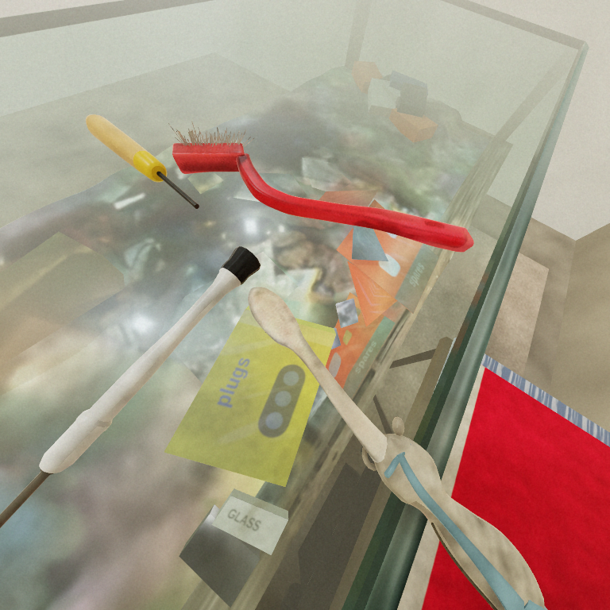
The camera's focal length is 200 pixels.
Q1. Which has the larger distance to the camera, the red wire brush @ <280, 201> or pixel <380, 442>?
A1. The red wire brush @ <280, 201>

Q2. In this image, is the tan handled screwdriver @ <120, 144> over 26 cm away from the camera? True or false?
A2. False

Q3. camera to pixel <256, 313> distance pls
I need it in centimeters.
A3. 7.6 cm

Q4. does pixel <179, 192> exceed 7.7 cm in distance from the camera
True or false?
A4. True

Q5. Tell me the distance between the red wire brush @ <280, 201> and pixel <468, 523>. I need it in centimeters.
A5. 14.3 cm

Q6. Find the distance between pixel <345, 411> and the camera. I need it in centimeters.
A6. 6.8 cm

